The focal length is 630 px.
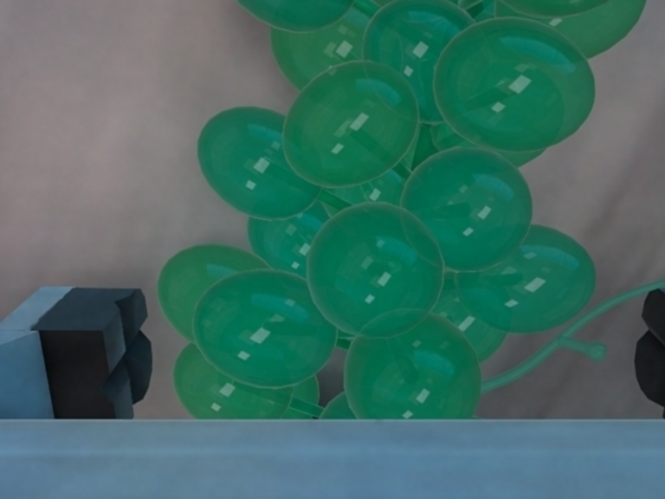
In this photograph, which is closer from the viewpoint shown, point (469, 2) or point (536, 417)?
point (469, 2)

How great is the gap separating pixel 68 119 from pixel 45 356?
0.057 m

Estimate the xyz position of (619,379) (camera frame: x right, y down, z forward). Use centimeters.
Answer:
(6.5, 2.9, 14.2)

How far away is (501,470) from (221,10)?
10.0 centimetres

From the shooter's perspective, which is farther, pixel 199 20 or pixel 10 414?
pixel 199 20

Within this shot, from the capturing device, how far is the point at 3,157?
12.6 centimetres

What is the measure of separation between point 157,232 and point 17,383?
54mm

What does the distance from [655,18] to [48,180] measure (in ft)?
0.395

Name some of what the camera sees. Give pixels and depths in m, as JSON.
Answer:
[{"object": "green grapes", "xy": [369, 220], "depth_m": 0.073}]

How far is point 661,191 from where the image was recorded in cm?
12.7

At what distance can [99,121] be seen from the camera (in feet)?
0.404

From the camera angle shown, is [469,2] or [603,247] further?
[603,247]

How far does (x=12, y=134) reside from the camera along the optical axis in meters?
0.124

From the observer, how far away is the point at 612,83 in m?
0.120

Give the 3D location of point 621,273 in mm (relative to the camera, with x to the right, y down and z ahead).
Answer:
(61, 5, 133)

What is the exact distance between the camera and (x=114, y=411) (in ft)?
0.283

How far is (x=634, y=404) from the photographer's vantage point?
144mm

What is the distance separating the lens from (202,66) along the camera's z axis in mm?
119
